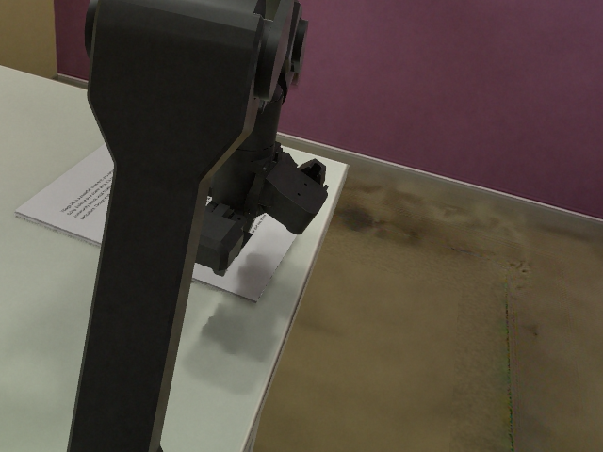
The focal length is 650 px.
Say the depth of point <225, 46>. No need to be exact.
The camera is 10in from point <225, 46>.
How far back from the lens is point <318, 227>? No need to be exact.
Depth: 32in.
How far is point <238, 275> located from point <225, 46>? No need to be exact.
I get 18in.
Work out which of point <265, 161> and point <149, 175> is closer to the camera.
Point <149, 175> is in front.
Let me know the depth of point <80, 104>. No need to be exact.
Roughly 38in.
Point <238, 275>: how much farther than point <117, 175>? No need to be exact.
Roughly 17in farther from the camera.
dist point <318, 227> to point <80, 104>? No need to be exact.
~16in
